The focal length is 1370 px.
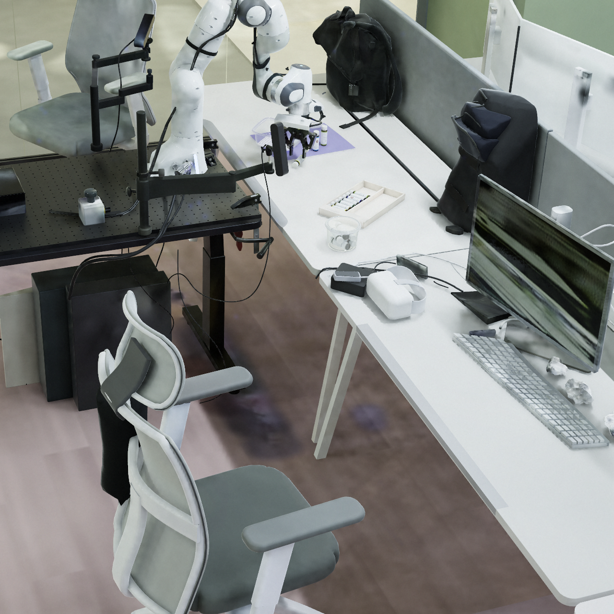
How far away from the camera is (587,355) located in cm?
376.2

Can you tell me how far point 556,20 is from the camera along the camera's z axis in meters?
6.167

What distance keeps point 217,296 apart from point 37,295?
2.229ft

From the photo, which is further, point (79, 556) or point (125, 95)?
point (125, 95)

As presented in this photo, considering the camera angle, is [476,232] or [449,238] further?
[449,238]

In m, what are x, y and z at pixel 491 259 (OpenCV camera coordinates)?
(0.549, -0.142, 4.060)

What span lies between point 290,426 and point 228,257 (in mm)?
1264

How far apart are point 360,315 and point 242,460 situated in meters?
0.828

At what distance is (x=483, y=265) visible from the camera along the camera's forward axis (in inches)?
161.60

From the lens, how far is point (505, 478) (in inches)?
138.47

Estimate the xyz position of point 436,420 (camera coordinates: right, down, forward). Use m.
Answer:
(0.352, 0.309, 3.726)

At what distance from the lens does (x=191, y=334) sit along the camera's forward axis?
5.397m

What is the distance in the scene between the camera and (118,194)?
475.0 cm

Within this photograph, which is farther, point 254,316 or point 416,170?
point 254,316

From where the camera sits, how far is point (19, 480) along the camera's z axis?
4.575m

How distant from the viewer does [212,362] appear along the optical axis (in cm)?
516.0

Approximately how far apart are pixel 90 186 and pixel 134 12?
4.996ft
